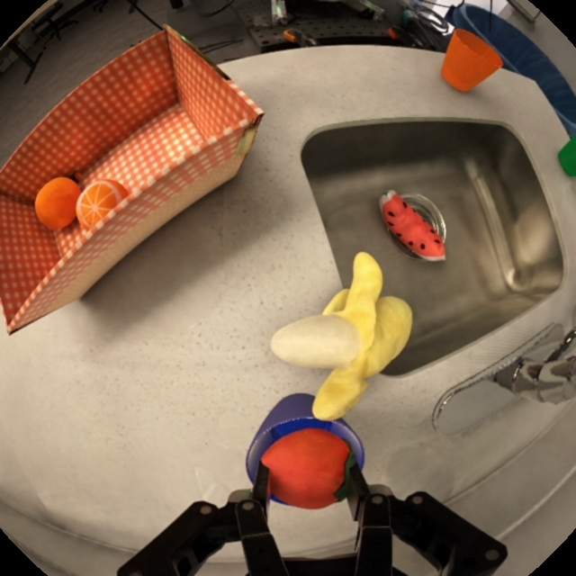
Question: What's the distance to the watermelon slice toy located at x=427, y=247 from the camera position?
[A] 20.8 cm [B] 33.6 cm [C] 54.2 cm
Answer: B

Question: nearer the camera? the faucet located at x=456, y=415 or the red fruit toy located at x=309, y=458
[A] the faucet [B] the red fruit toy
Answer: B

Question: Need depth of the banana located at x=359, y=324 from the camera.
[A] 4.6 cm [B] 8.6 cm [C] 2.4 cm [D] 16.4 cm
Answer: D

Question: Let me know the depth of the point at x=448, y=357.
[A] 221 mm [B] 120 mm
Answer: A

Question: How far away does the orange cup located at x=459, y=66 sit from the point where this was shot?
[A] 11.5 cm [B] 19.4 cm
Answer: B

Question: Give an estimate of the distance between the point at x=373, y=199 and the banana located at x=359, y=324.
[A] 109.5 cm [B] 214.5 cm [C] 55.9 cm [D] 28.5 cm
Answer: D

